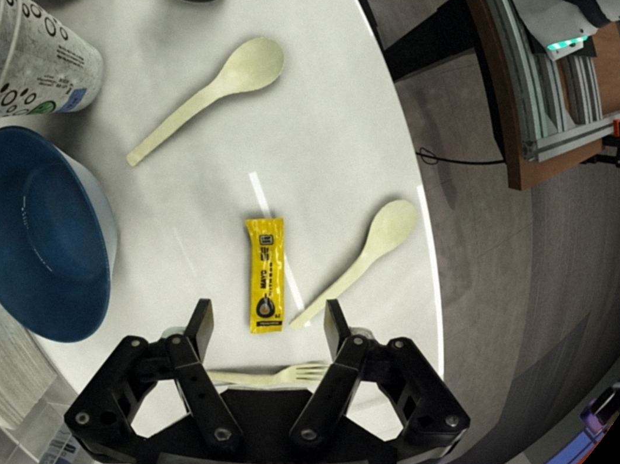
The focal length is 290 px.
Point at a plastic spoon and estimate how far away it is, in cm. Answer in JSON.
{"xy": [258, 53], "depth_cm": 19.4}
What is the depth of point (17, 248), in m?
0.200
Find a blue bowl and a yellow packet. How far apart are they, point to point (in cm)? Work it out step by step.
Blue bowl: pixel (61, 295), depth ≈ 20.5 cm
Yellow packet: pixel (262, 275), depth ≈ 21.7 cm
Offset across the image ≈ 19.2 cm
Depth offset = 21.7 - 20.5 = 1.2 cm
Total distance = √(offset across the image² + depth offset²) = √(19.2² + 1.2²) = 19.2 cm
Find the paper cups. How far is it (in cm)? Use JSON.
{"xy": [50, 57], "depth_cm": 12.1}
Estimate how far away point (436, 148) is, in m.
1.064
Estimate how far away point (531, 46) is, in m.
0.269
